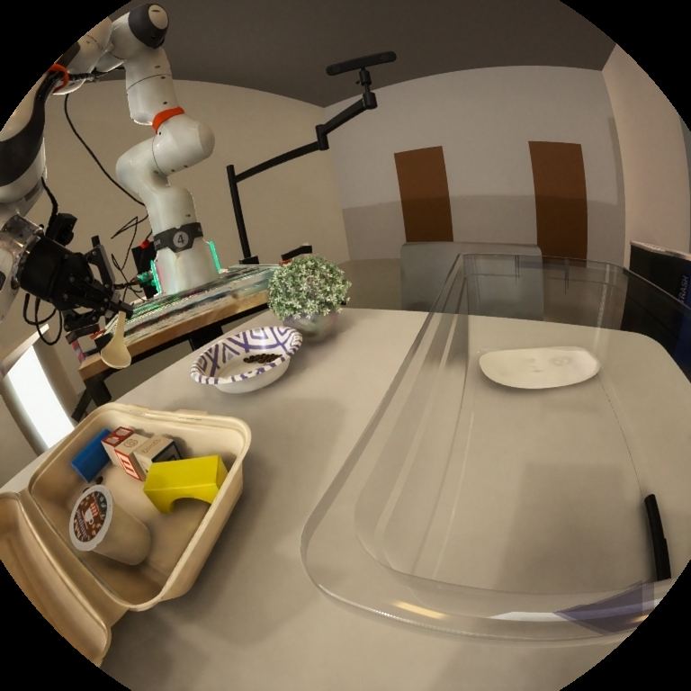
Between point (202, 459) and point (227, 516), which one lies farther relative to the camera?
point (202, 459)

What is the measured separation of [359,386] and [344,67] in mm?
720

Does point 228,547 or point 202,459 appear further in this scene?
point 202,459

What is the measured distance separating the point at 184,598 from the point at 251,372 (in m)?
0.22

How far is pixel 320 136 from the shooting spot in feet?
2.22

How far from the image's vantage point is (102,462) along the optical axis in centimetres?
19.2

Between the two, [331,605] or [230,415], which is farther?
[230,415]

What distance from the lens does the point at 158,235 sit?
1.545 ft

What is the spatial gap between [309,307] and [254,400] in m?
0.14

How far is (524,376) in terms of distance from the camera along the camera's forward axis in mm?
239

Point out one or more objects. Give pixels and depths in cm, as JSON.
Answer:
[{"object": "yellow block", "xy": [165, 484], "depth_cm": 14.8}, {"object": "small cup", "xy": [109, 517], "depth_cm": 10.1}, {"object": "green potted plant", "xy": [301, 295], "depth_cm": 34.9}, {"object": "white spoon", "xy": [117, 359], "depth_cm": 23.4}, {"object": "patterned bowl", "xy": [228, 365], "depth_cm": 37.3}, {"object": "wooden cube", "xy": [132, 463], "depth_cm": 17.5}]

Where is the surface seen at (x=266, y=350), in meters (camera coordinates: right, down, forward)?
(-0.114, 0.007, 0.394)

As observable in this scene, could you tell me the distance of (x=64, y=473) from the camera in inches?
6.35

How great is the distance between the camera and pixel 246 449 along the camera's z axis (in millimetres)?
160

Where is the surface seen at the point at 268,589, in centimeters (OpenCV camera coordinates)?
(-4.4, 13.9, 11.2)

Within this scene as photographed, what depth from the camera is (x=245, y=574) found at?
12.1 cm

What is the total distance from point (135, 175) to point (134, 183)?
0.80 inches

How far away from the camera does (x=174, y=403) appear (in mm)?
310
